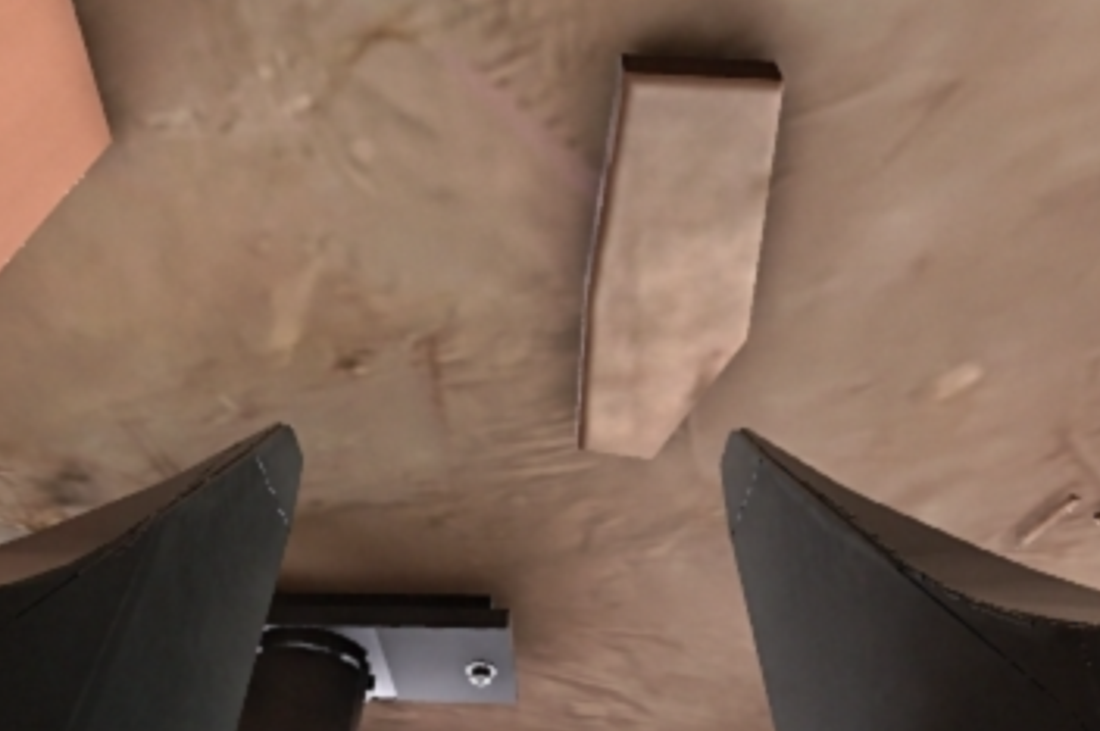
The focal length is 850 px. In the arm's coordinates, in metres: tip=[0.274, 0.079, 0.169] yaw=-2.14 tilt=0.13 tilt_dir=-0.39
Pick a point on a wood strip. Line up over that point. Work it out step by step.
Wood strip: at (692, 292)
Spot straight below the gripper: (532, 87)
Offset right in the image ~ 0.053 m
Offset up in the image ~ -0.064 m
Image right, in the arm's axes = (cos(yaw), sin(yaw)) = (cos(-2.14), sin(-2.14)) = (-0.539, -0.842)
Image up, in the arm's axes = (-sin(yaw), cos(yaw)) = (0.842, -0.539)
Move = offset right * image right + offset up * image up = 0.053 * (-0.539, -0.842) + (-0.064) * (0.842, -0.539) = (-0.082, -0.010) m
Goal = tip + move = (0.274, 0.079) + (-0.082, -0.010) = (0.192, 0.069) m
Distance to move = sqrt((-0.082)**2 + (-0.010)**2) = 0.083 m
Lined up before the move (within 0.02 m)? 0.083 >= 0.02, so no
